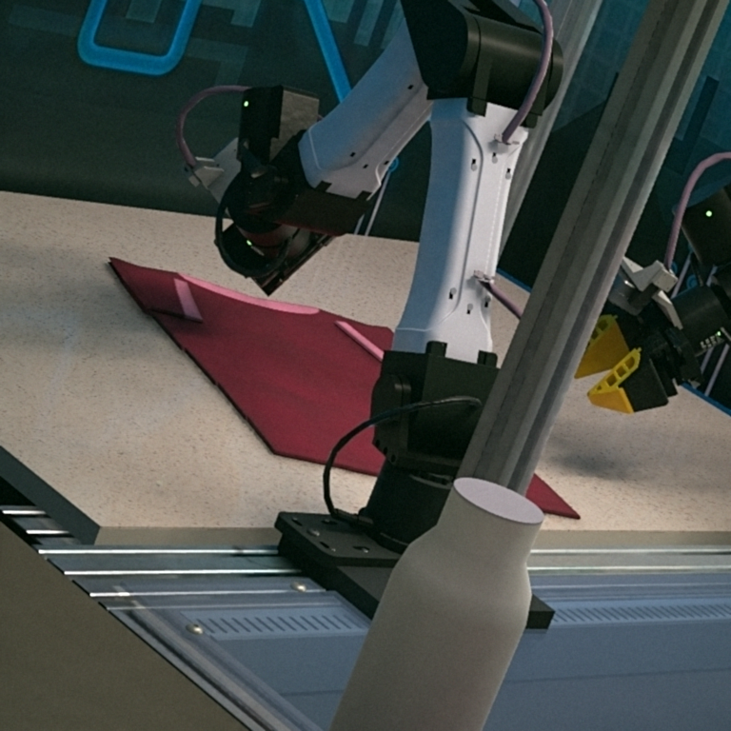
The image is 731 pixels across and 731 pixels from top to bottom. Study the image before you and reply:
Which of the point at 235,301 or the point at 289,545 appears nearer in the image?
the point at 289,545

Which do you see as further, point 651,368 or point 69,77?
point 69,77

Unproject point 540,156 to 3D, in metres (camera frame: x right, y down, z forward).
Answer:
(0.206, -0.246, 3.182)

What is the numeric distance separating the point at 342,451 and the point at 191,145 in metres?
0.684

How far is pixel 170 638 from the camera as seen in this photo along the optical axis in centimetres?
178.4

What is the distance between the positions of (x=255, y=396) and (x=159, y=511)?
348 millimetres

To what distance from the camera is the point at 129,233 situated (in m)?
2.699

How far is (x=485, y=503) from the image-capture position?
132.1 cm

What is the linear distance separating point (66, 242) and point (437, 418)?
2.265ft

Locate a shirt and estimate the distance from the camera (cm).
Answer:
(292, 400), 235.6 cm

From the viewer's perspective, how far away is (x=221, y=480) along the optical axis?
2.109 m

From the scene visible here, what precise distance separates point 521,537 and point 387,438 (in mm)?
692

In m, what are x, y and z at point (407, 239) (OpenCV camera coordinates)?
(0.050, -0.148, 3.162)

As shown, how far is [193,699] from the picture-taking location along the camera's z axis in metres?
1.673

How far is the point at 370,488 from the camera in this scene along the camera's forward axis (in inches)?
87.54

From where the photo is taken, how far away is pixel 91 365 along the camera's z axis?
2.258 metres

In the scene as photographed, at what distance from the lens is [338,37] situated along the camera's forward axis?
293.5cm

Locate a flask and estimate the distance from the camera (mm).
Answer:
(432, 665), 1321 mm
